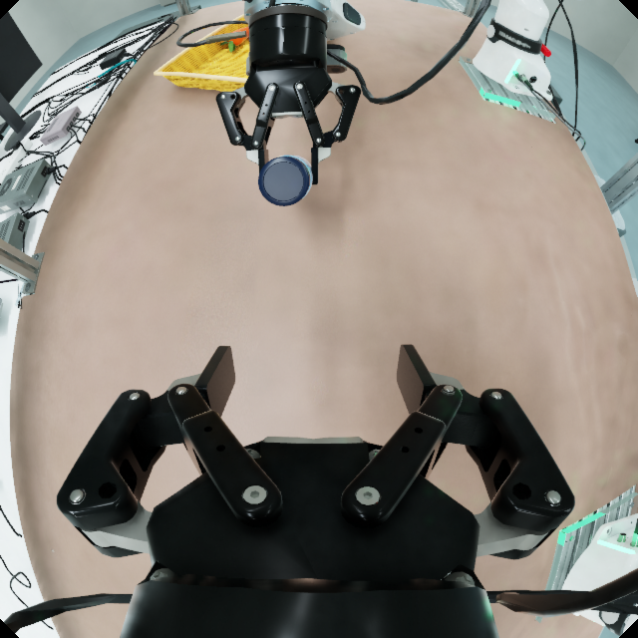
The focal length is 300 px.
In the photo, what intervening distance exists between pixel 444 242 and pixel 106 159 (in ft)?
2.125

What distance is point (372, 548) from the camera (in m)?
0.051

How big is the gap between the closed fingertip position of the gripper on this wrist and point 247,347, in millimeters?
209

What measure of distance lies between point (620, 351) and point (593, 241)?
0.207m

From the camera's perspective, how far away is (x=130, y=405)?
90 mm

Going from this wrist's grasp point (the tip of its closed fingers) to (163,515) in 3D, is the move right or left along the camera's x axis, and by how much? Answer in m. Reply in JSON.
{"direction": "left", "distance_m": 0.036}

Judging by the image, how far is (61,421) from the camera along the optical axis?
0.324 metres

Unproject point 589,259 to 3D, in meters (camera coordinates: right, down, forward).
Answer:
(0.480, -0.105, 0.376)

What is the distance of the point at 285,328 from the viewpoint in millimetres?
355

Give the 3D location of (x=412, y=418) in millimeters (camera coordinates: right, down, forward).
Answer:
(28, 29, 84)

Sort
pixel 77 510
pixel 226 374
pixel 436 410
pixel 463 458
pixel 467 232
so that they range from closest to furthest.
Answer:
pixel 77 510
pixel 436 410
pixel 226 374
pixel 463 458
pixel 467 232

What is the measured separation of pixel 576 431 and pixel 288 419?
0.419 meters

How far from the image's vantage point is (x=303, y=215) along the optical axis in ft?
1.289

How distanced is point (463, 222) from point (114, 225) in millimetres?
547

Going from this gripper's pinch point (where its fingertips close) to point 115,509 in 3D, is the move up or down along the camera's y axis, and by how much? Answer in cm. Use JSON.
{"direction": "down", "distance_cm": 3.1}

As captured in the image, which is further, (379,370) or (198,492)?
(379,370)

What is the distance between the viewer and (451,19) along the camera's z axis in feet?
2.037

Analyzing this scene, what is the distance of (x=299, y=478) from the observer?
0.071m

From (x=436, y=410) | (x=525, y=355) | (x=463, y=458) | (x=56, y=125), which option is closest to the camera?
(x=436, y=410)

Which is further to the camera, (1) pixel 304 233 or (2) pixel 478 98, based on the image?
(2) pixel 478 98

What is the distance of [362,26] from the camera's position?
0.707ft

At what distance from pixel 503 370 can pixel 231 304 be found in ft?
1.177

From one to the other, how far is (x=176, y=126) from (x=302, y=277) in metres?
0.419

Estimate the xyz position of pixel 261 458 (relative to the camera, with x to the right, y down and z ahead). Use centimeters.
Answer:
(-1.6, 3.9, 7.7)

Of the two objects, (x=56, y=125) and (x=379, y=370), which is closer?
(x=379, y=370)

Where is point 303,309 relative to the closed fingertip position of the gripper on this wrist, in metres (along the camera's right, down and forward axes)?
(-0.017, -0.029, 0.202)

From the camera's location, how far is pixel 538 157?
1.419ft
